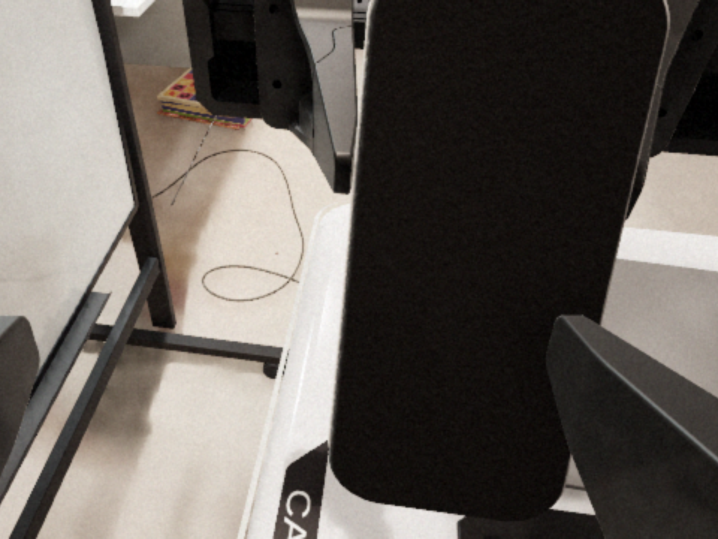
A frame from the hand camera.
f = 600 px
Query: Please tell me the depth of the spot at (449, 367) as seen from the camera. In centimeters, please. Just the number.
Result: 13.9
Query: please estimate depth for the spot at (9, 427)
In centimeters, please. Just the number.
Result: 8.9
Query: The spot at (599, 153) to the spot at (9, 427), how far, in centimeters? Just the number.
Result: 11.7
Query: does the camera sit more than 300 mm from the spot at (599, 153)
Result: No
